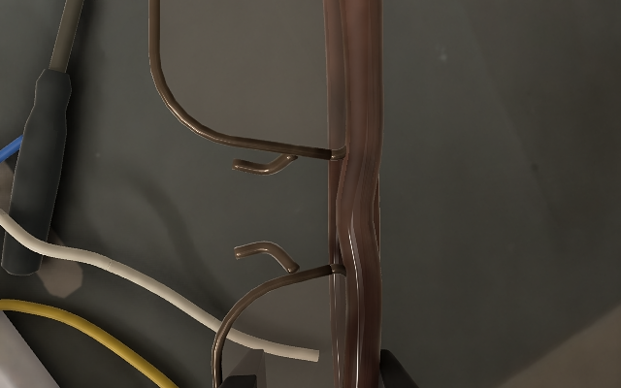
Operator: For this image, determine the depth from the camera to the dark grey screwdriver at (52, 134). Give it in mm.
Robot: Approximately 163 mm.
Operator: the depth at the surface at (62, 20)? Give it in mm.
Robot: Approximately 165 mm.
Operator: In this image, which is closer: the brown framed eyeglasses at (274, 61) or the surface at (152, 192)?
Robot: The brown framed eyeglasses at (274, 61).
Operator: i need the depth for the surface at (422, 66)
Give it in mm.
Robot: Approximately 172 mm.
